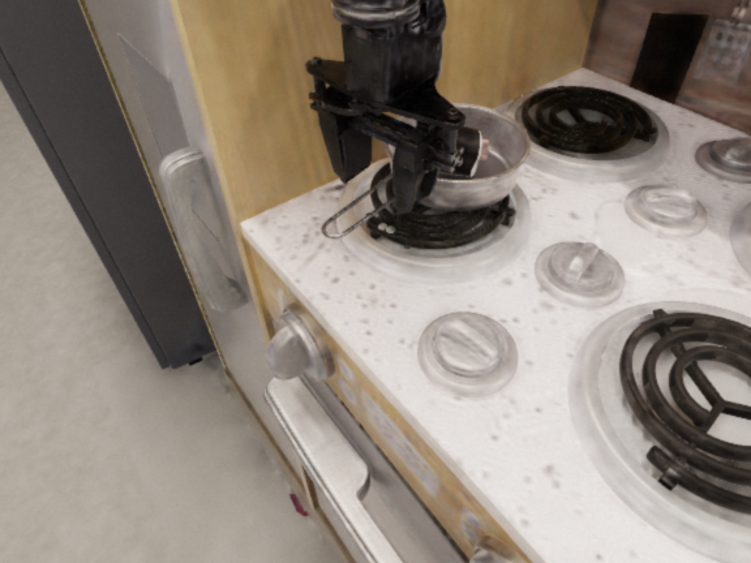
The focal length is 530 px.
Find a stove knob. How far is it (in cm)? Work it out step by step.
Pixel: (463, 349)
Edges: (433, 346), (504, 346)
Span in the image = 504 - 433 = 71 px
True span ≈ 3.7 cm
Distance = focal length · true span / span in the image = 530 · 3.7 / 71 = 27.6 cm
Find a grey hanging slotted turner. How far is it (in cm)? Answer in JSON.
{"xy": [703, 74], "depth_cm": 39.5}
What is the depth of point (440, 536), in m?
0.318
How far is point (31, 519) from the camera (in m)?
0.815
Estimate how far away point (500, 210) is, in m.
0.344
